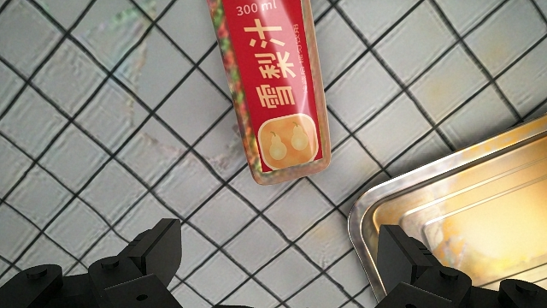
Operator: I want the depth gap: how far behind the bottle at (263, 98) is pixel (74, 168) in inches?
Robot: 2.4 inches
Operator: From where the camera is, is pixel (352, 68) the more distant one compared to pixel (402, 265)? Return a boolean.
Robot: True
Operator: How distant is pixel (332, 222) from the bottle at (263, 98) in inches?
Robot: 4.9 inches
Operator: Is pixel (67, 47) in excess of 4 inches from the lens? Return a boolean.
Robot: True
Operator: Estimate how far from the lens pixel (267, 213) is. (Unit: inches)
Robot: 10.7 inches
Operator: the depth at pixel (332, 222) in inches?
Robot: 10.8 inches
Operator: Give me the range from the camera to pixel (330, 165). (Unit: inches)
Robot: 10.2 inches
